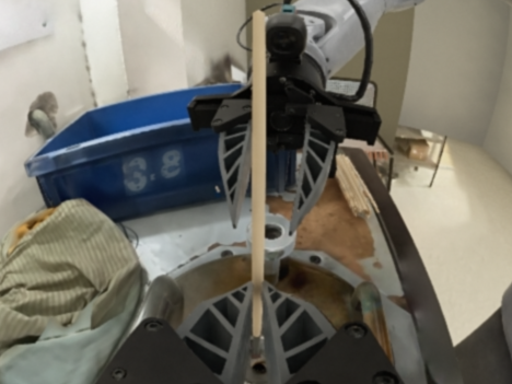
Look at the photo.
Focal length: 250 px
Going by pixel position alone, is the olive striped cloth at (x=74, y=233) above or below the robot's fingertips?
In the picture, the olive striped cloth at (x=74, y=233) is above the robot's fingertips.
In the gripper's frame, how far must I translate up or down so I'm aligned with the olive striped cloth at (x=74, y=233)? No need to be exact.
It's 1 centimetre down in the gripper's frame.
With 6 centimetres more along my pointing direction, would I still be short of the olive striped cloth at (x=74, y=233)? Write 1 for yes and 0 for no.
1
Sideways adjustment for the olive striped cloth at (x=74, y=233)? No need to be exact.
It comes to 23 centimetres to the left.
